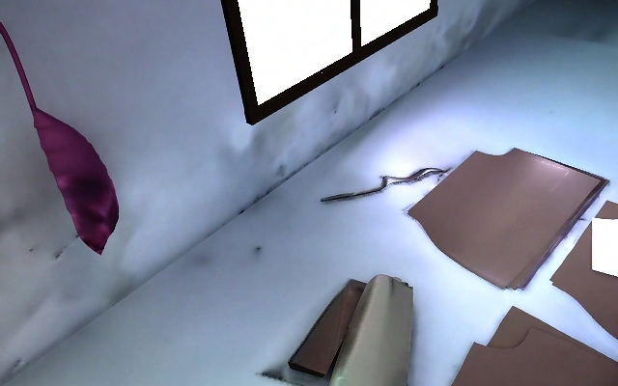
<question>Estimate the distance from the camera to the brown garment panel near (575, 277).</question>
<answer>4 ft</answer>
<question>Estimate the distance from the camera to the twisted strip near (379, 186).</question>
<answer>5 ft</answer>
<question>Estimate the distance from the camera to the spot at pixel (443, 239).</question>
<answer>4 ft</answer>
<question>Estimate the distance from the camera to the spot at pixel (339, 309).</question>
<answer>4 ft</answer>
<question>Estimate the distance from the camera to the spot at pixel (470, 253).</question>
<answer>4 ft</answer>
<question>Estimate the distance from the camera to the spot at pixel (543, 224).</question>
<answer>4 ft</answer>
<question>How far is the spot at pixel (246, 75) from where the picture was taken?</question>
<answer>4 ft</answer>
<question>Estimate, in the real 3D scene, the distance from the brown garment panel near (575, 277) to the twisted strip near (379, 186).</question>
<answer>2 ft</answer>
